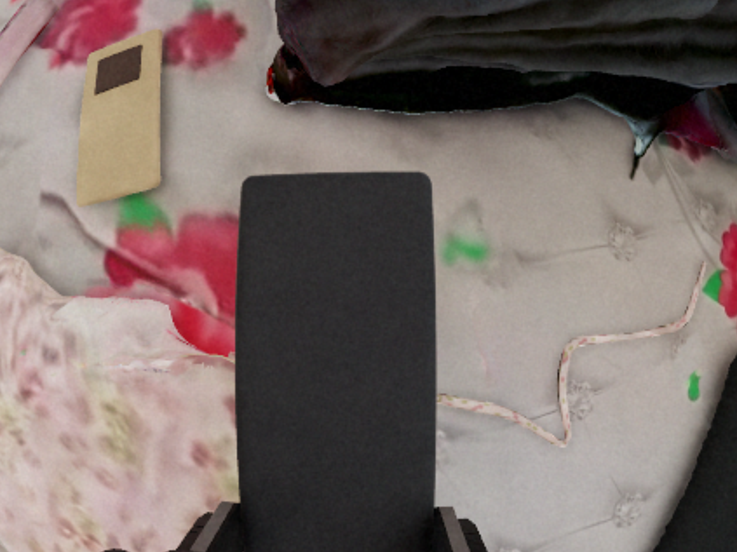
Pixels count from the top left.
How far from the camera would you say the beige rectangular slab at <131, 115> is?
[A] 0.138 m [B] 0.067 m [C] 0.286 m [D] 0.032 m
C
Estimate how far from the lens the spot at <98, 89> is.
[A] 0.171 m [B] 0.288 m [C] 0.061 m [D] 0.102 m
B
Who's closer to the camera, the dark grey garment at <612, 23> or the spot at <115, 171>?
[A] the spot at <115, 171> [B] the dark grey garment at <612, 23>
B
Please tell me whether the spot at <246, 284> or the spot at <230, 425> is farther from the camera.
[A] the spot at <246, 284> [B] the spot at <230, 425>
B
So how far away from us is the dark rectangular block at <316, 331> in this picture?
[A] 0.046 m [B] 0.144 m [C] 0.067 m [D] 0.098 m
B
Say the depth of the spot at <413, 274>.
[A] 0.146 m [B] 0.088 m [C] 0.053 m
A
depth of the spot at <401, 430>
[A] 0.139 m [B] 0.254 m
A
Quick one: depth of the spot at <279, 277>?
[A] 0.147 m [B] 0.082 m [C] 0.045 m [D] 0.025 m
A
